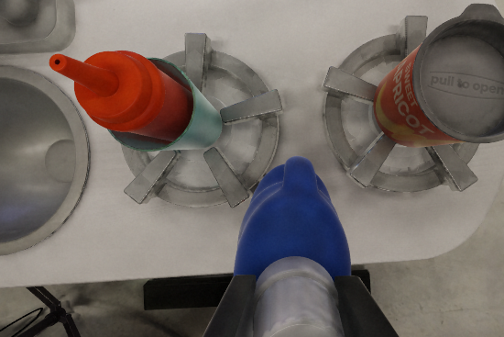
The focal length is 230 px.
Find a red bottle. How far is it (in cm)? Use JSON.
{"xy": [119, 103], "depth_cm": 8.9}
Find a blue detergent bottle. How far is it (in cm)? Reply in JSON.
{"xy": [287, 201], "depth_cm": 7.6}
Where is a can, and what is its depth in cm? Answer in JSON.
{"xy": [413, 126], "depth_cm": 13.1}
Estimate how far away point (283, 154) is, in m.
0.196
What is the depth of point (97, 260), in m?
0.195
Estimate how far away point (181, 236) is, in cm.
19.5
